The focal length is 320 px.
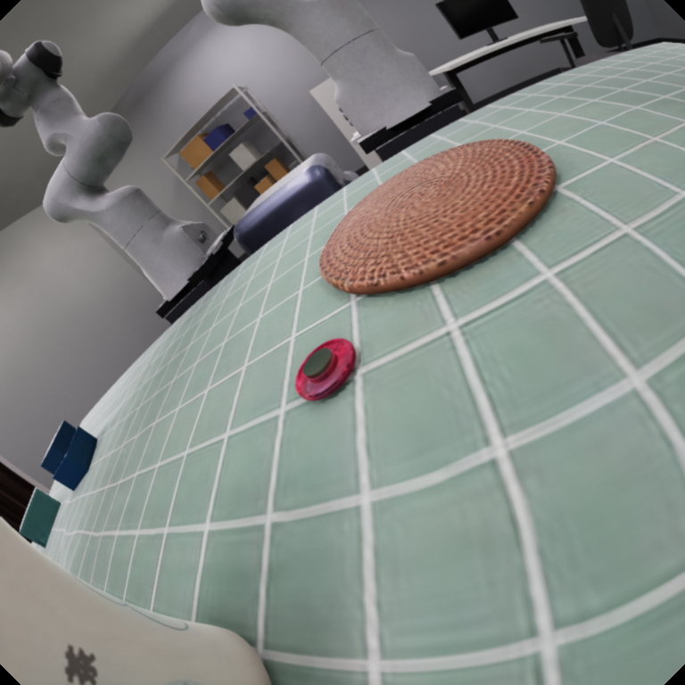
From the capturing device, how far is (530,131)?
0.540 feet

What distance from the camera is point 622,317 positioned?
6.5cm

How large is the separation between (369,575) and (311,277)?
177mm

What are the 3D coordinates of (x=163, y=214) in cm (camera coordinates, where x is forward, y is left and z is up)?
(52.5, 34.4, 24.6)

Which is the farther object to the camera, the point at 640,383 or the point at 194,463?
the point at 194,463

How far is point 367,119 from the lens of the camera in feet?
1.291

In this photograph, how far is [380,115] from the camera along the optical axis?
0.377 meters

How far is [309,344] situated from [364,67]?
1.371ft

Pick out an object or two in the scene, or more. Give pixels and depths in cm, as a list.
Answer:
- brown woven round coaster (453,196): 14.9 cm
- round pink button magnet (338,354): 12.8 cm
- blue box (65,465): 28.6 cm

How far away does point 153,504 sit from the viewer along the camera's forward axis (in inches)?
5.85

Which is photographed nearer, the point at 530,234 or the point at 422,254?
the point at 530,234

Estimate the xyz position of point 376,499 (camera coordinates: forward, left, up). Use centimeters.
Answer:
(7.9, -0.9, -4.2)

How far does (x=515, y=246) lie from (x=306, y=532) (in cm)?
12.3

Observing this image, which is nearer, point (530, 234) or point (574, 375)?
point (574, 375)

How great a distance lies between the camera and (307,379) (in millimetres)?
130

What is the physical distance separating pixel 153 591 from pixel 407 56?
1.999ft

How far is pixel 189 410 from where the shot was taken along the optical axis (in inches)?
7.75

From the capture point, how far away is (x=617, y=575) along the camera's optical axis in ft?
0.108
